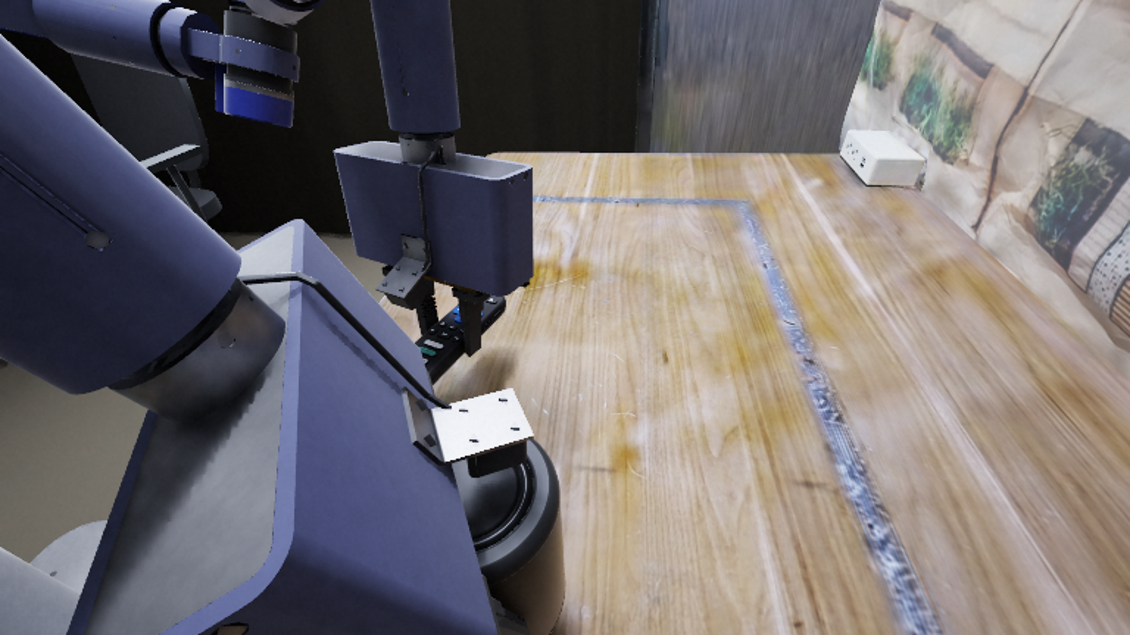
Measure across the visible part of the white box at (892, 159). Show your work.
True span ≈ 13.5 cm
Endpoints: (841, 159), (925, 159)
Span in pixels = 925 - 841 = 84 px
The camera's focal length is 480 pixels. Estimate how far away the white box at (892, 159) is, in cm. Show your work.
Distance = focal length * true span / span in pixels = 480 * 13.5 / 84 = 77.1 cm
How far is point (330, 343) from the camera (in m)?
0.142
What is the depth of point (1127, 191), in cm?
41.3
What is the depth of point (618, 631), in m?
0.285
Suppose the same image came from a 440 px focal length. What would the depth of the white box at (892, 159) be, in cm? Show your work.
Distance = focal length * true span / span in pixels = 440 * 13.5 / 84 = 70.7 cm
